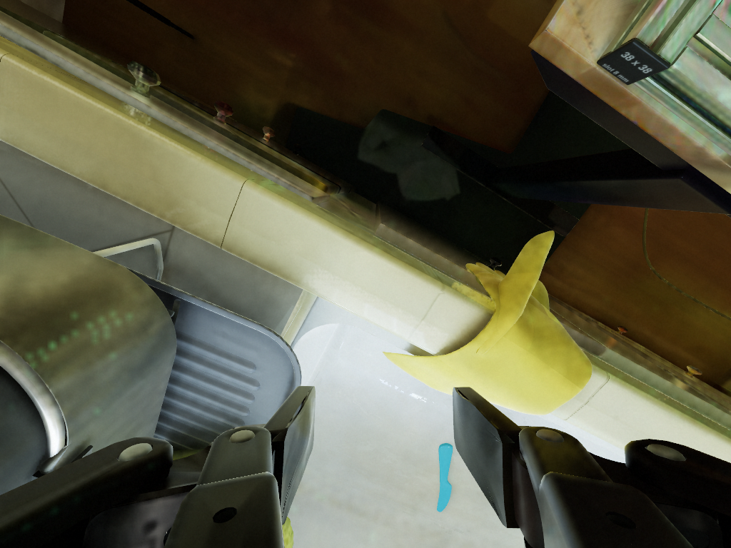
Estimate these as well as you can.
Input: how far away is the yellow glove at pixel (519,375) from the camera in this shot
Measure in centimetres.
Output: ~19.7 cm.
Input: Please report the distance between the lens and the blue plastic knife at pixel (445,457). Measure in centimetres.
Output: ~48.4 cm.
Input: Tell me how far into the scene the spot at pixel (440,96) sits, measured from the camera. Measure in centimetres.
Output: ~95.5 cm.
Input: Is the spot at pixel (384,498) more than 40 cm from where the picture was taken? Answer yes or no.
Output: Yes.
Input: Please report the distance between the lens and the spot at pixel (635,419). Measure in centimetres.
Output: ~22.3 cm.
